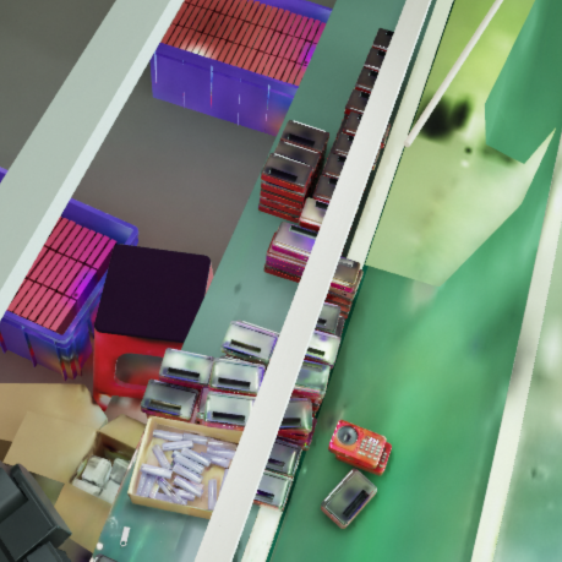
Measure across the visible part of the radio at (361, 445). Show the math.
True span ~ 11.3 cm
Endpoints: (333, 434), (381, 454)
Span in pixels = sqrt((381 - 333)**2 + (454 - 434)**2) = 52 px
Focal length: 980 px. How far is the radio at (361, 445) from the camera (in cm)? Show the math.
Depth = focal length * true span / span in pixels = 980 * 11.3 / 52 = 213.0 cm
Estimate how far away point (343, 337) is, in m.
2.344
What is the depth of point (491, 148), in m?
2.719
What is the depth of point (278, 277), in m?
2.403
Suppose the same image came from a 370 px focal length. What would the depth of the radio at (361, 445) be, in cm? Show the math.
Depth = focal length * true span / span in pixels = 370 * 11.3 / 52 = 80.4 cm
